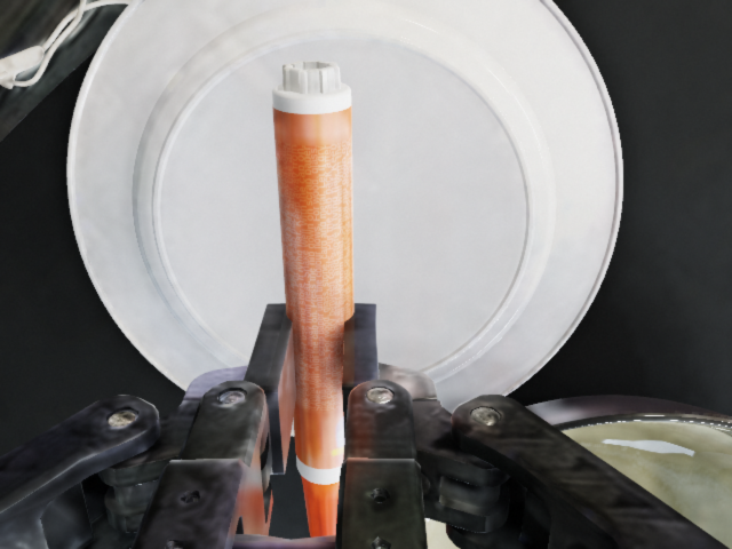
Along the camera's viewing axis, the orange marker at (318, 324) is 14.8 cm out.
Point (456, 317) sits 23.3 cm from the camera.
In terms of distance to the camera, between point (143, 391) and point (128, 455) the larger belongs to point (143, 391).
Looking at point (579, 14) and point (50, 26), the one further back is point (50, 26).
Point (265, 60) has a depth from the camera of 19.7 cm.
